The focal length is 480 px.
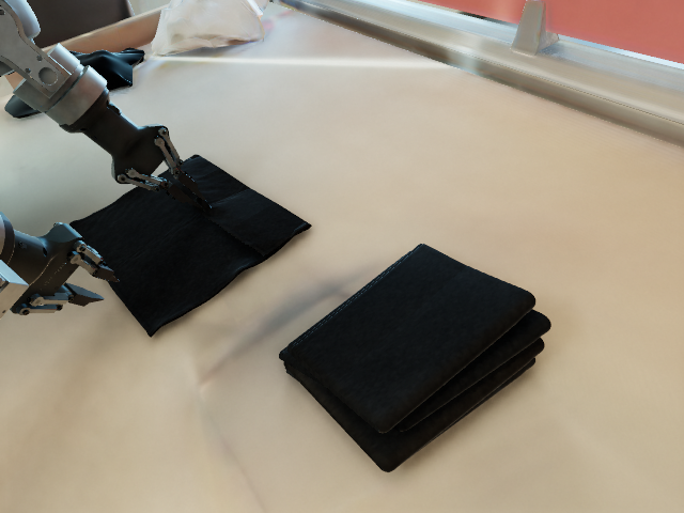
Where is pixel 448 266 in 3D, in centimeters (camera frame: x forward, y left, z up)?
(46.7, -10.3, -1.0)

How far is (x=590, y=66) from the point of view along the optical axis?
71.5 centimetres

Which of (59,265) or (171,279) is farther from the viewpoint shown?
(171,279)

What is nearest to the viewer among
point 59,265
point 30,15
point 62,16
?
point 59,265

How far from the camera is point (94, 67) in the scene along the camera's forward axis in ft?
3.660

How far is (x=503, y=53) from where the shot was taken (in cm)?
82.5

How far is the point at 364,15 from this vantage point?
1104mm

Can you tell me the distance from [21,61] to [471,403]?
53.1 cm

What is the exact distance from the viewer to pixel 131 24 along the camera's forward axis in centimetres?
130.1

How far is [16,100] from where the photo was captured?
114.3 cm

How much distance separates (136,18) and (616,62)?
1.180 meters

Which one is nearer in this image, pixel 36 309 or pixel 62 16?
pixel 36 309

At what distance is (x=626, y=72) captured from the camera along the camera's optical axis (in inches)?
26.87

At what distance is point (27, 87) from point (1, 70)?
0.084 feet

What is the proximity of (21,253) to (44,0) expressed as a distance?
1.393 m

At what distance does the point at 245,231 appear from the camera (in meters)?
0.628

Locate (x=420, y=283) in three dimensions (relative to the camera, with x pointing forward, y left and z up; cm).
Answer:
(46.3, -7.5, -2.6)
